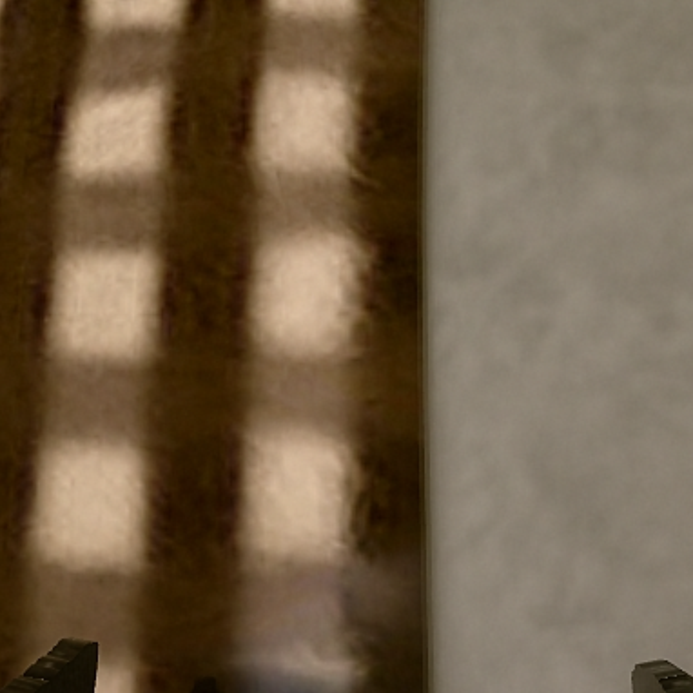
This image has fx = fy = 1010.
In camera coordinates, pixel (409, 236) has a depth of 154mm.
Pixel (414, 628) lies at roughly 137mm from the camera.
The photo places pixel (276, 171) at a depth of 161mm.
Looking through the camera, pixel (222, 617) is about 142mm away.
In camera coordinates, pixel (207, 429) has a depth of 149mm.
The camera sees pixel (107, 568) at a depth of 146mm.
